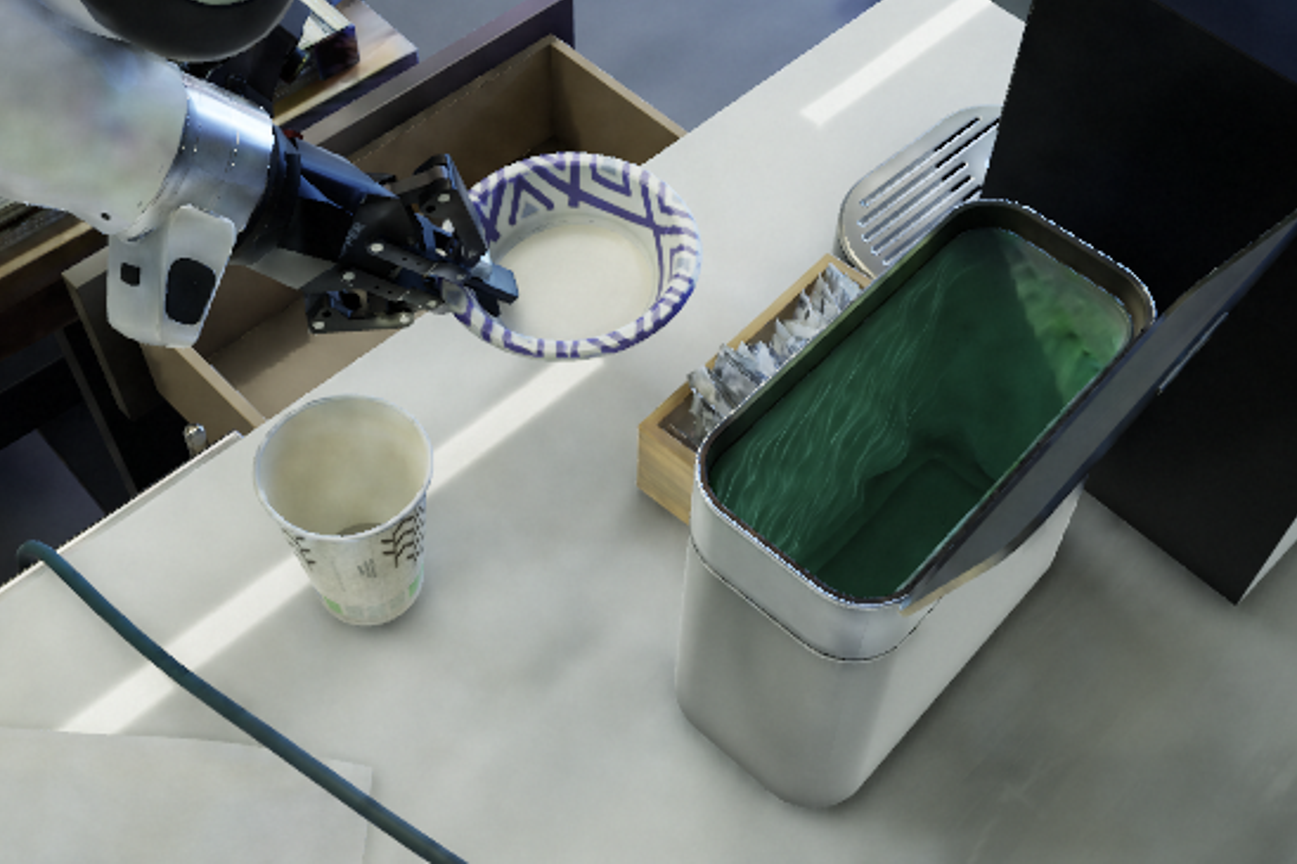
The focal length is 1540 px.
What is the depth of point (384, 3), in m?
2.47
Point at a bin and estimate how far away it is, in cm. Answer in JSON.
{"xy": [765, 571], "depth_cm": 64.9}
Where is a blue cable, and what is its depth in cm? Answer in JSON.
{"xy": [140, 642], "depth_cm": 77.3}
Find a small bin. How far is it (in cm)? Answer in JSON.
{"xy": [753, 694], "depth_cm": 73.5}
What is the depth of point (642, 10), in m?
2.48
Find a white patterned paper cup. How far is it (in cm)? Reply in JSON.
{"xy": [313, 486], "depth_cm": 83.1}
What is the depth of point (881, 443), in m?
0.85
